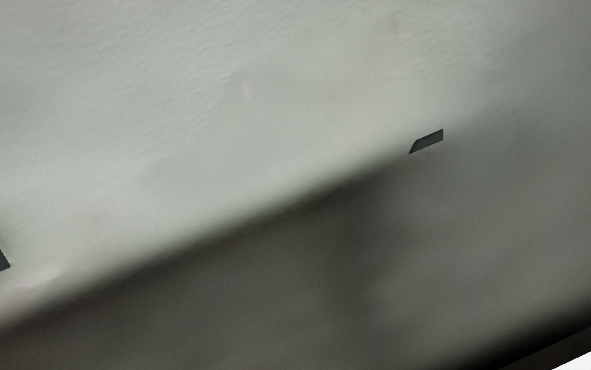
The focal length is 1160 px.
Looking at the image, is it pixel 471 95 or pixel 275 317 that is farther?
pixel 275 317

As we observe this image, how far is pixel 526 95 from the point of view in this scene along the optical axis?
176.3 cm

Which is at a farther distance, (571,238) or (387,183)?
(571,238)

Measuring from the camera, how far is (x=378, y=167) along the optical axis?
1740mm

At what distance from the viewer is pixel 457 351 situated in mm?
2347

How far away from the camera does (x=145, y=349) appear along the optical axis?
1.845 m

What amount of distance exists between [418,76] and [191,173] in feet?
1.126

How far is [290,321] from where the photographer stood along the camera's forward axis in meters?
1.972

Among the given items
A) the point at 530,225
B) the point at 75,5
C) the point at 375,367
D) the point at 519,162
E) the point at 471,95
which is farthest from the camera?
the point at 375,367

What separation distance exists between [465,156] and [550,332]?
80.0 cm

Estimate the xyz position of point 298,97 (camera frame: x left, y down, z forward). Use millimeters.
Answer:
(-5, -116, 1539)

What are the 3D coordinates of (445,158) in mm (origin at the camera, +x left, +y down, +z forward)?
(-232, -41, 1798)

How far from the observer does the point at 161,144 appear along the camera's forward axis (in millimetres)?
1493

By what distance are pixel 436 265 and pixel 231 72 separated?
73.6cm

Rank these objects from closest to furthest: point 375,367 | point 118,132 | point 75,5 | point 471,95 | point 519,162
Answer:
point 75,5 < point 118,132 < point 471,95 < point 519,162 < point 375,367

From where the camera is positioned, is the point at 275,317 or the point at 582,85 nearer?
the point at 582,85

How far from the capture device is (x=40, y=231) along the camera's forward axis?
152.0 cm

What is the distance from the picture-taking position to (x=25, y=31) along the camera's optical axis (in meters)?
1.259

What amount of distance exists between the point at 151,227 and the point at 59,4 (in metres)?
0.445

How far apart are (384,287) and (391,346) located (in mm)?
226

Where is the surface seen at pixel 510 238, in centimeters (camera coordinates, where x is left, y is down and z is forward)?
(-38.6, 9.6, 208.4)

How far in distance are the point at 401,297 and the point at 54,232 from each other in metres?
0.755

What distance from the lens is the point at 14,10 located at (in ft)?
4.043
